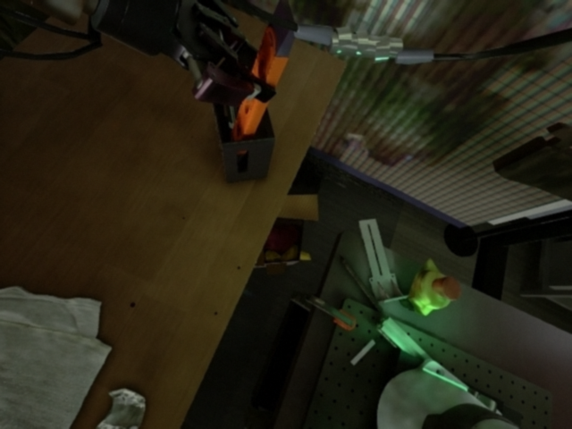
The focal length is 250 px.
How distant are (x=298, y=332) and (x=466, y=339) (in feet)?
1.140

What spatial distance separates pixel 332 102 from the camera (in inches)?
41.47

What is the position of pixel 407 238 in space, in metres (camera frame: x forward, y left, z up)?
(1.493, -0.712, -0.139)

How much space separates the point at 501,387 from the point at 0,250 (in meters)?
0.905

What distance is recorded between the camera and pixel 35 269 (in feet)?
1.296

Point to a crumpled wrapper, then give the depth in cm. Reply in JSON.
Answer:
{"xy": [127, 410], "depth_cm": 36.0}

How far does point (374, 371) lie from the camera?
0.456 m

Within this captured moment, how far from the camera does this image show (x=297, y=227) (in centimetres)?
134.8

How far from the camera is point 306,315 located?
605mm

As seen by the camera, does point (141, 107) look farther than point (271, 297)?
No

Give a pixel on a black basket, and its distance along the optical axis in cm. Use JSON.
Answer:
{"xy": [256, 164], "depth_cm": 43.8}

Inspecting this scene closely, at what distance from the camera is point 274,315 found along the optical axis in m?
1.248

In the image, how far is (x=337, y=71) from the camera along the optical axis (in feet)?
2.028

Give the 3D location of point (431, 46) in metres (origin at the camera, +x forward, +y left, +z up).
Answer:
(0.730, -0.418, 0.482)

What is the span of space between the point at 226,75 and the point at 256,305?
1.168m

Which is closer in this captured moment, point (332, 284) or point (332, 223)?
point (332, 284)

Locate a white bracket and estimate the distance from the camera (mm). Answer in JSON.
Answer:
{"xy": [383, 283], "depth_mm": 517}

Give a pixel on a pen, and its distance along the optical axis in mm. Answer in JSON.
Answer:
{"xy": [353, 274], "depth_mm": 506}

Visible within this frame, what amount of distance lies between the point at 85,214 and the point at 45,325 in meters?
0.172

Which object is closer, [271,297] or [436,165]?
[436,165]

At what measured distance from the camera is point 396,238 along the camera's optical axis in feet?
4.859
